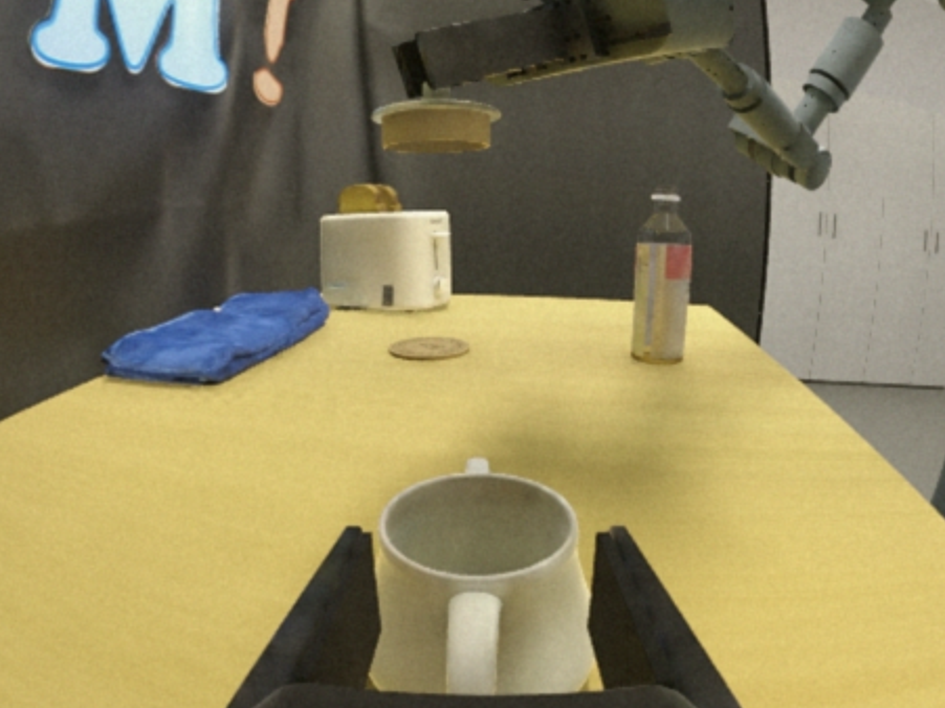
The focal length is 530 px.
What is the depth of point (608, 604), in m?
0.10
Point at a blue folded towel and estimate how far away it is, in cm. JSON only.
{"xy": [200, 361], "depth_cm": 49.7}
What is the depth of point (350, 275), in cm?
88.2
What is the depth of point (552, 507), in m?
0.18
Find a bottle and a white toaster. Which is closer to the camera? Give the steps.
Bottle: pixel (661, 308), depth ≈ 56.2 cm
White toaster: pixel (422, 252), depth ≈ 83.5 cm
Compare the depths: 56.2 < 83.5
Closer: bottle
